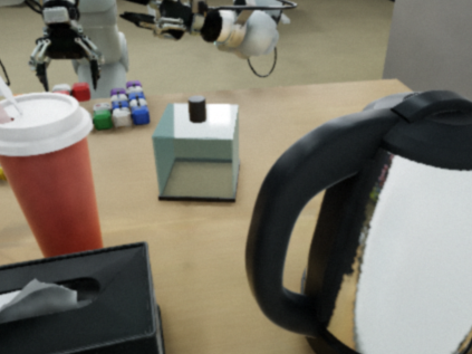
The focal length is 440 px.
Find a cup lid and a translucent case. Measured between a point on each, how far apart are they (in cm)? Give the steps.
Cup lid: at (42, 112), depth ≈ 38.4 cm
Translucent case: at (196, 141), depth ≈ 54.0 cm
Difference across the image ≈ 11.6 cm
Depth difference = 54.0 − 38.4 = 15.6 cm
Straight-line distance = √(difference across the image² + depth difference²) = √(11.6² + 15.6²) = 19.4 cm
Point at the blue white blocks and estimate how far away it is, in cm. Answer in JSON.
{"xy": [137, 114], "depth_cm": 76.2}
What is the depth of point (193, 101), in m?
0.558
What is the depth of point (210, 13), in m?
0.855
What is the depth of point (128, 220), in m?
0.554
